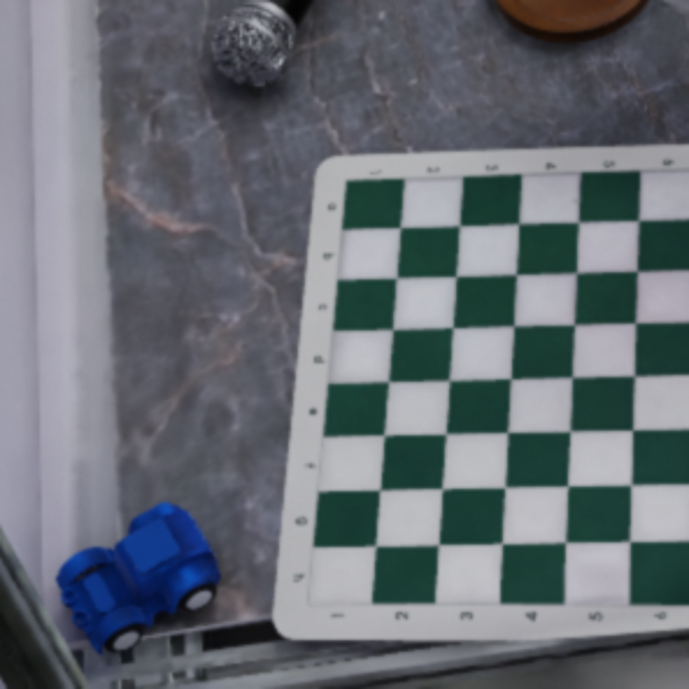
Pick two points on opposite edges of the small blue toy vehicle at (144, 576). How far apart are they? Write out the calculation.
True size ≈ 8.8 cm
Opposite edges: (72, 617), (206, 541)
Apparent size = √((206 - 72)² + (617 - 541)²) = 154 px
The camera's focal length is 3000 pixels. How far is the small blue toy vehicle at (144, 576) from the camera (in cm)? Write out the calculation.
Distance = focal length × true size / apparent size = 3000 × 8.8 / 154 = 171.4 cm
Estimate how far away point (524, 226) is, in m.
1.849
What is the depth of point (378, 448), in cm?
177.7
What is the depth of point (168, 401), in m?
1.813
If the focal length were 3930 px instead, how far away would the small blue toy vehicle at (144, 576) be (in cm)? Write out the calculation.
Distance = focal length × true size / apparent size = 3930 × 8.8 / 154 = 224.6 cm
